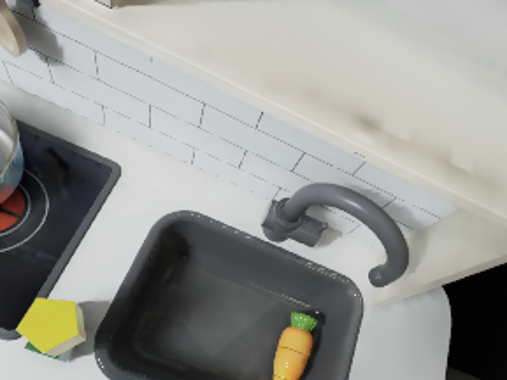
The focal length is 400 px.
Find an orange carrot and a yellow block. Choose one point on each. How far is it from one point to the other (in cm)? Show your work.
Orange carrot: at (290, 349), depth ~ 43.9 cm
Yellow block: at (51, 328), depth ~ 28.7 cm
Gap across the image ~ 18.0 cm
Depth gap = 43.9 - 28.7 = 15.2 cm
Distance = sqrt(gap across the image**2 + depth gap**2) = sqrt(18.0**2 + 15.2**2) = 23.6 cm
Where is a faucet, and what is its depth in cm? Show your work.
Location: (304, 226)
Opposite edges: (264, 213), (312, 232)
Apparent span = sqrt((312 - 264)**2 + (232 - 213)**2) = 52 px
True span ~ 5.3 cm
Depth = focal length * true span / apparent span = 400 * 5.3 / 52 = 40.8 cm
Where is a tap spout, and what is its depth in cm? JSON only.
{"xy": [386, 225], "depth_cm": 33.0}
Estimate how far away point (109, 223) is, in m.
0.40
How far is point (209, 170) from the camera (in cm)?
44.9
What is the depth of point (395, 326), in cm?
45.8
